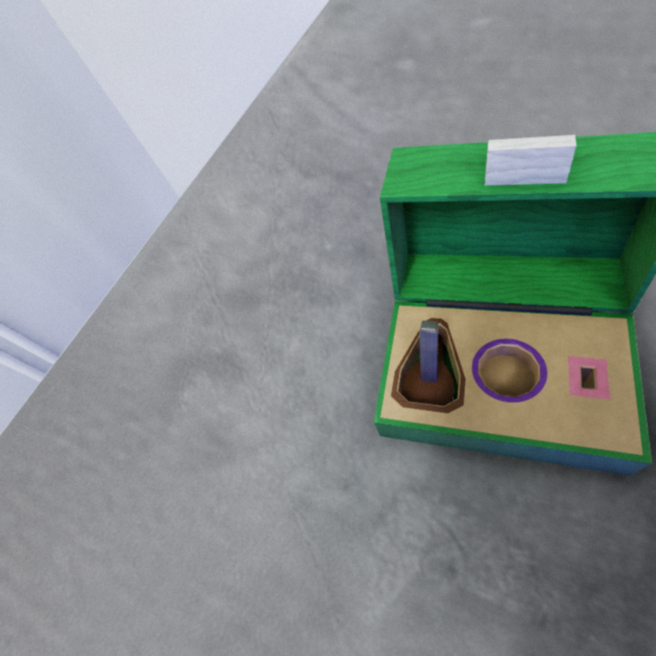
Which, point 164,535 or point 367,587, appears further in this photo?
point 164,535

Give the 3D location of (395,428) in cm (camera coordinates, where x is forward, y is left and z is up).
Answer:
(20.9, -3.3, -5.0)

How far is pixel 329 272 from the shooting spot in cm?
29.5

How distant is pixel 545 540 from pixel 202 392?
20.2 cm

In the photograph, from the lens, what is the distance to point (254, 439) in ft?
0.806

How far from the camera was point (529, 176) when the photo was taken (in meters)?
0.166

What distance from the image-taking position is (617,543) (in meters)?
0.181

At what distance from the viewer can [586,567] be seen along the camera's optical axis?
180 millimetres

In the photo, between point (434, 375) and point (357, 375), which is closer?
point (434, 375)

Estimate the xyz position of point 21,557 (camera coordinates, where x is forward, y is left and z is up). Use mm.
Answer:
(244, 177, -132)

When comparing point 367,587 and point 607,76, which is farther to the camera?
point 607,76

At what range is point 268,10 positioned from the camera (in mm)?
644

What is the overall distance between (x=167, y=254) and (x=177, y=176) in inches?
35.76

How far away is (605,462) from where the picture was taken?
18.4 cm

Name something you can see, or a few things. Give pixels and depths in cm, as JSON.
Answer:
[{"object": "case", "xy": [525, 338], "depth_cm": 21.2}]

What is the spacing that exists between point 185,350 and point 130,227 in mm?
960

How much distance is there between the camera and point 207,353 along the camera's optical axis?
285mm

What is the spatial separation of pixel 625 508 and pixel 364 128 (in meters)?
0.325
